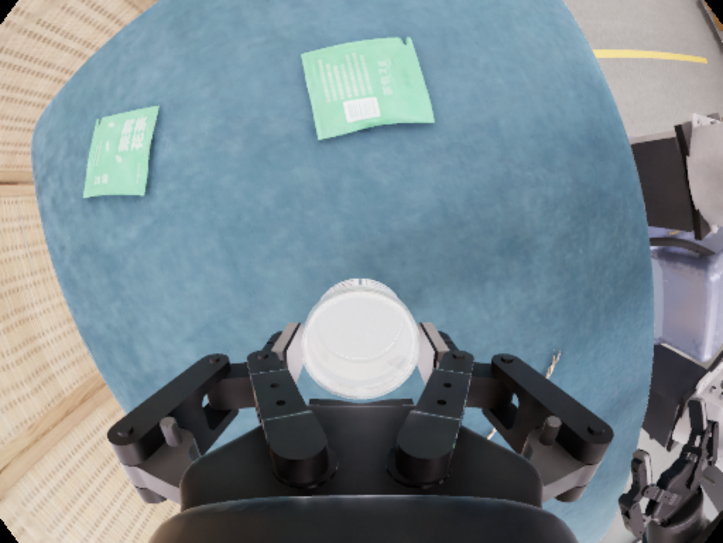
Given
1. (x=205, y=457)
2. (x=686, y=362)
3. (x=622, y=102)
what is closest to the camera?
(x=205, y=457)

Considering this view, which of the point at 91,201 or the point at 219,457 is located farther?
the point at 91,201

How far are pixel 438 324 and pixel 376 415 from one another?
0.193 meters

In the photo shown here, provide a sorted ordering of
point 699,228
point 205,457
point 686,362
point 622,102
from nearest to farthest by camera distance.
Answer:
point 205,457 → point 699,228 → point 686,362 → point 622,102

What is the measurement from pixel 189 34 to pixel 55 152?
227mm

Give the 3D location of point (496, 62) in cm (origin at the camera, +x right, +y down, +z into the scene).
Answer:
(12.5, -19.2, 21.2)

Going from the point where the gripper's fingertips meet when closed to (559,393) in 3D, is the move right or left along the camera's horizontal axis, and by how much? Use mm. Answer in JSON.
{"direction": "right", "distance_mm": 63}

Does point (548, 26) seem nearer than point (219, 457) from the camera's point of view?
No

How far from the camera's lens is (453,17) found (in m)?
0.203

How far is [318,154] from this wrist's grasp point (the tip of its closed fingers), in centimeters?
15.6

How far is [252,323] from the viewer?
0.255 metres

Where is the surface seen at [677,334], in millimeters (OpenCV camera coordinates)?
(609, 121, 341)

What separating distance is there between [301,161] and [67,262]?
317 mm

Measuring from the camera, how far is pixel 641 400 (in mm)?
294

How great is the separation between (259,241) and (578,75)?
1.193 ft

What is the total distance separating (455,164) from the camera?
0.232 metres

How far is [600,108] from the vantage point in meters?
0.218

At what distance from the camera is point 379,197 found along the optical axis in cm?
23.7

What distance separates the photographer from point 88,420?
37.7 centimetres

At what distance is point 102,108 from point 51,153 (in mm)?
111

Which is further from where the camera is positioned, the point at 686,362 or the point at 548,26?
the point at 686,362

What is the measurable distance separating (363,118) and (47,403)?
70.3cm

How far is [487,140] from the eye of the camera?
22.8 cm

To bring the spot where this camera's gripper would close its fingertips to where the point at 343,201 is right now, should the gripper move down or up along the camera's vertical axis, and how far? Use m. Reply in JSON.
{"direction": "up", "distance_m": 0.092}

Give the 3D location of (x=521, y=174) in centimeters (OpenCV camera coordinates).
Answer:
(14.3, -8.6, 23.3)

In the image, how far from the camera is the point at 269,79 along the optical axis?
215 millimetres

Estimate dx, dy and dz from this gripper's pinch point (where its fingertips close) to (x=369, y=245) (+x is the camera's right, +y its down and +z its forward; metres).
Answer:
(0.007, -0.057, 0.093)
